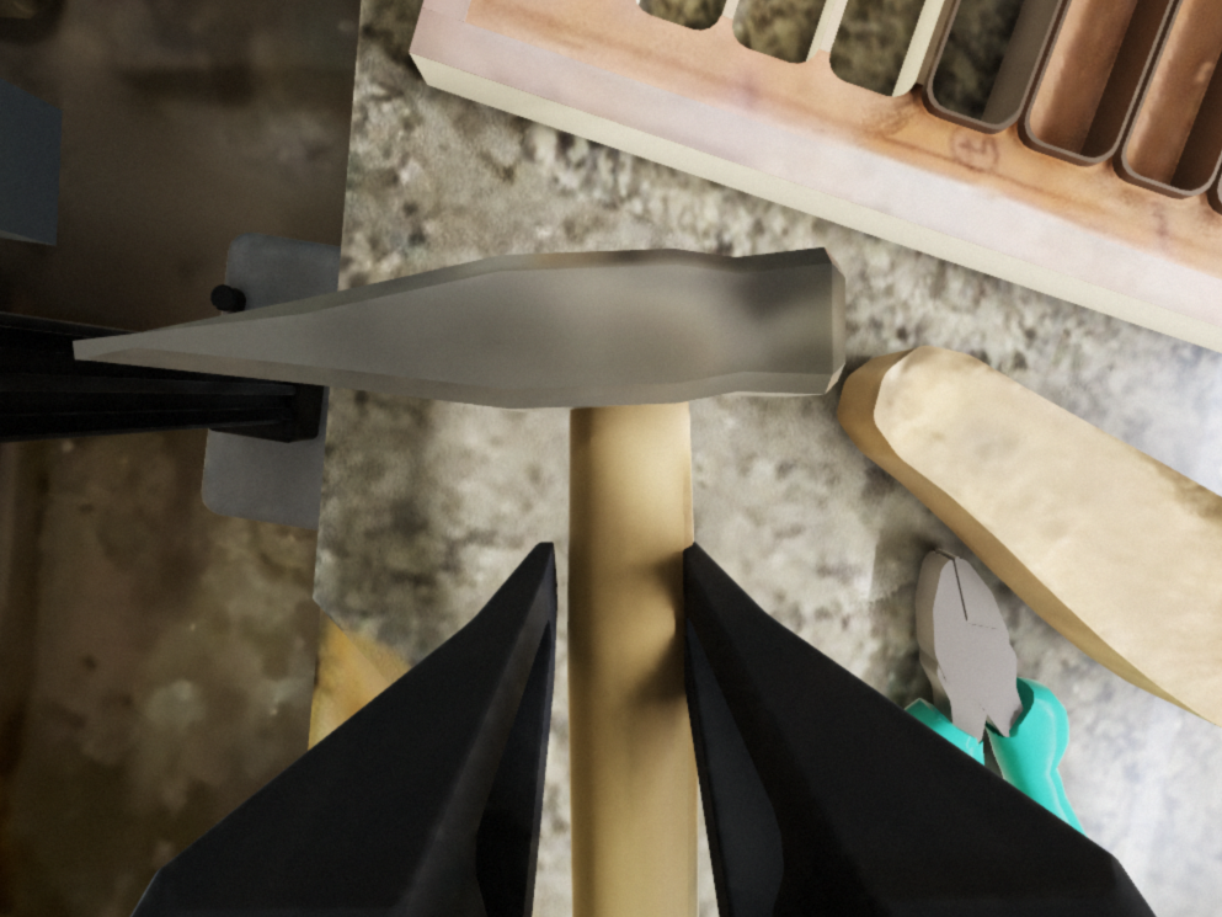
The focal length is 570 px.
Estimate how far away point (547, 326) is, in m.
0.09
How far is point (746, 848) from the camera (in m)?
0.08
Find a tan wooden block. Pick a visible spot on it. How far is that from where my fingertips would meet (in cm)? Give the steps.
Where the fingertips would meet: at (616, 566), depth ≈ 11.4 cm
Tan wooden block: at (1055, 479), depth ≈ 13.3 cm
Ahead = object depth − fingertip depth = 13.3 − 11.4 = 1.9 cm
Right of the fingertips ≈ 10.3 cm
Down from the fingertips ≈ -1.6 cm
Straight-line distance = √(ahead² + right² + down²) = √(1.9² + 10.3² + (-1.6)²) = 10.6 cm
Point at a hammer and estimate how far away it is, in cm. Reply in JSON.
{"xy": [575, 321], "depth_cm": 9.1}
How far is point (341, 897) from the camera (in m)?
0.04
